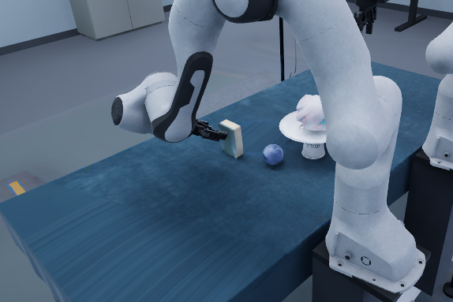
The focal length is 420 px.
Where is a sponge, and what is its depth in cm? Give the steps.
Location: (232, 148)
Endpoints: (228, 120), (233, 156)
Apparent span = √((233 − 228)² + (156 − 120)²) = 36 px
Real span ≈ 11.5 cm
Distance = focal length × real span / apparent span = 420 × 11.5 / 36 = 134.2 cm
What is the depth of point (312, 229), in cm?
104.3
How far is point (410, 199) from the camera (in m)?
1.373
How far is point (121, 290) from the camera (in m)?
0.906
